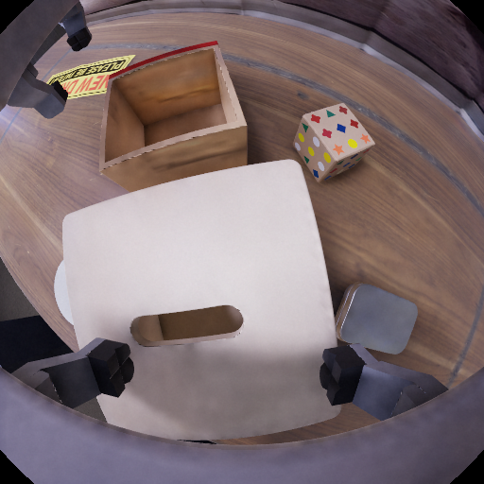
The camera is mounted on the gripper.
State the distance between the gripper fingertips and the light brown cube. Measure in inches. Round it. Leave out the unit. Answer: 8
How far does the hand have to reach forward to get level with the spot at [195, 279], in inches? Round it. Leave out the unit. Answer: 1
Q: in the gripper's frame, how should the end effector translate to align with the spot at [195, 279], in inches? Round it. Leave out the unit. Use signs: + is right and down. Answer: [-1, -1]
Would lining up on the spot at [214, 73] mean heading right? Answer: no
How much reach is still needed along the approach axis to get level with the spot at [153, 65], in inches? Round it. Leave out the unit. Answer: 3
how much to move the arm left or right and up or down so it lines up with the spot at [153, 65]
Measure in inches. Round it. Leave out the unit. Use signs: + is right and down. Answer: [-3, -8]
